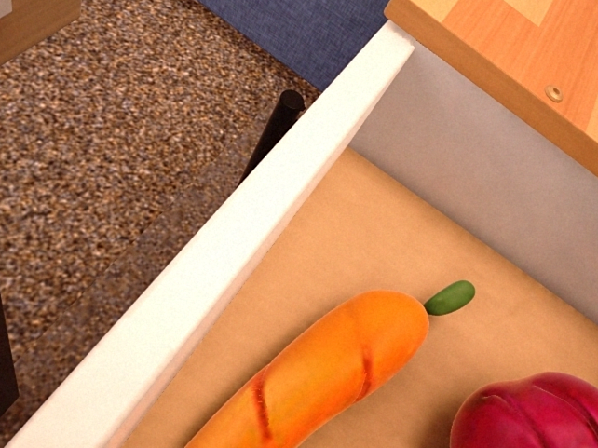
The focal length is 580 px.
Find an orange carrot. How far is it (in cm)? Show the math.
Location: (344, 362)
Edge pixels: (302, 333), (357, 402)
Apparent size = √((357 - 302)² + (402 - 333)²) = 88 px
Actual size ≈ 2.6 cm
Distance from the camera = focal length · actual size / apparent size = 580 · 2.6 / 88 = 17.1 cm
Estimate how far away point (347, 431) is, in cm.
19.4
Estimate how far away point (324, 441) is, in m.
0.19
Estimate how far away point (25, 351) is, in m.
0.55
